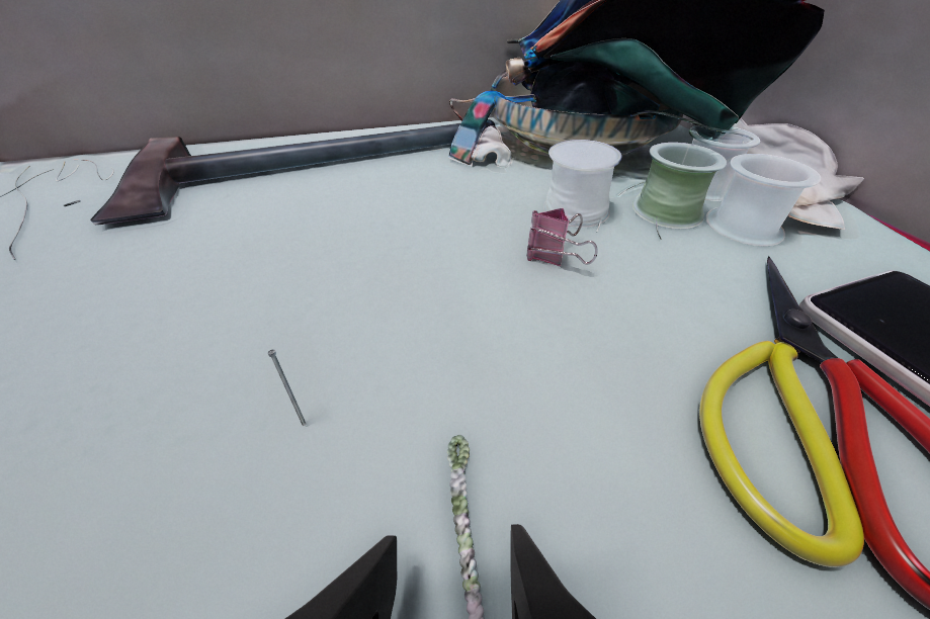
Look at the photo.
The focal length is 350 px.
How far do you have to raise or lower the gripper, in its own frame, to point straight at the green thread spool at (679, 204)? (Unit: centimetres)
up: 11.3 cm
Say the move that gets the fingers lined up with the black phone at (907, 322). (Unit: centimetres)
right: 20.9 cm, then up: 4.6 cm
How far away along the pointing direction is the hammer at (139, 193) from the gripper fingertips? (Unit: centimetres)
approximately 16.6 cm
Would the gripper have to move left or right to meet the empty white spool at (764, 185)?
right
The point at (8, 563): lateral and vertical shift needed to align the TCP? (Unit: centimetres)
left: 13.7 cm, then down: 1.5 cm
how far left right up down to get on the hammer
(Unit: centimetres)
left: 24.8 cm, then up: 12.4 cm
In the camera on the hand, the empty white spool at (764, 185) is how much up or down from the gripper center line? (Unit: centimetres)
up: 12.1 cm
State the distance between the gripper fingertips and the crumpled multicolour fabric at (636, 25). (Unit: centimetres)
approximately 31.5 cm
